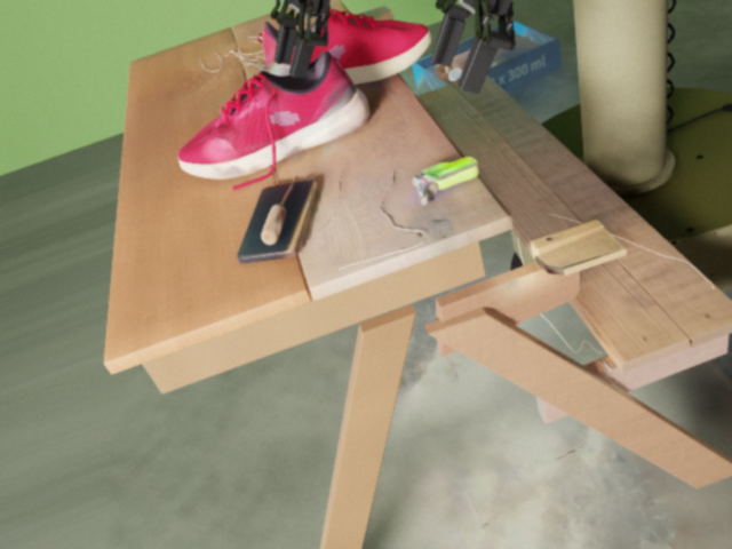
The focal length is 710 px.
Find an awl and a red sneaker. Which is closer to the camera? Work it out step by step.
Awl: pixel (273, 221), depth: about 86.8 cm
Red sneaker: pixel (220, 151), depth: about 101.9 cm
Compare the depths: 86.8 < 101.9
Closer to the camera: awl
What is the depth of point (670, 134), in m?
1.511
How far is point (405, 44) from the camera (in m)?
1.158
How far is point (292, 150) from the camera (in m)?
1.045
